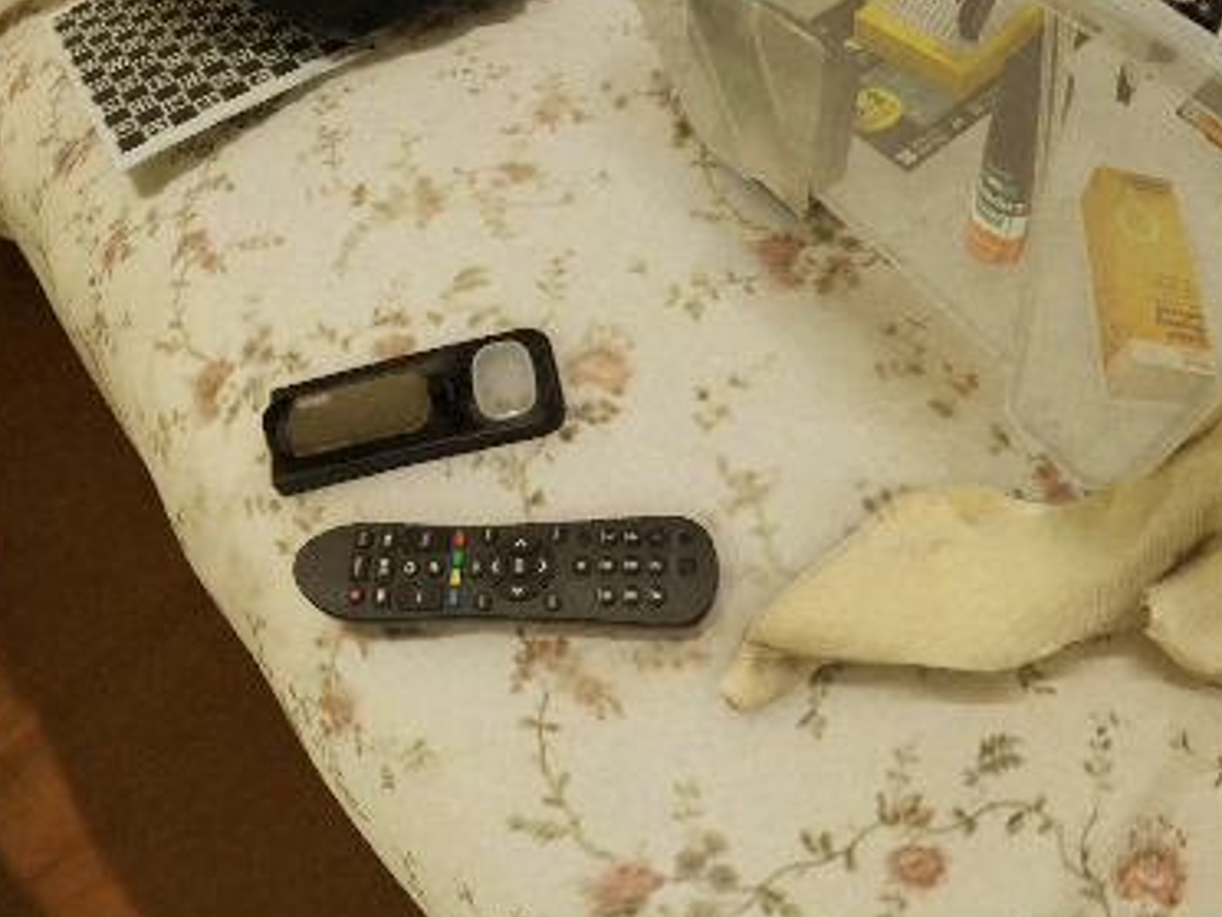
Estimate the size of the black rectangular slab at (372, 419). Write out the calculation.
Physical span ≈ 14.8 cm
Edges: (266, 444), (557, 376)
Span in pixels = sqrt((557 - 266)^2 + (444 - 376)^2) = 299 px
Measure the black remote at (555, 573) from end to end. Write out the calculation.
Physical span ≈ 18.9 cm
Edges: (293, 573), (719, 573)
Span in pixels = 719 - 293 = 426 px
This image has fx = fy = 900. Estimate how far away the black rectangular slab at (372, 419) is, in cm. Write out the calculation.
Depth = focal length * physical span / span in pixels = 900 * 14.8 / 299 = 44.5 cm
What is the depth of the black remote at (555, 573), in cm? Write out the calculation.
Depth = focal length * physical span / span in pixels = 900 * 18.9 / 426 = 39.9 cm
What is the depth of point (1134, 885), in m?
0.28
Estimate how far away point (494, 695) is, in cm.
38.4
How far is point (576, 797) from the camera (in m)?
0.36
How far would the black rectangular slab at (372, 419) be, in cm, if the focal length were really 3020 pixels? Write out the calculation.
Depth = focal length * physical span / span in pixels = 3020 * 14.8 / 299 = 149.5 cm
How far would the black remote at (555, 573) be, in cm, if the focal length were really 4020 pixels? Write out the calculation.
Depth = focal length * physical span / span in pixels = 4020 * 18.9 / 426 = 178.4 cm
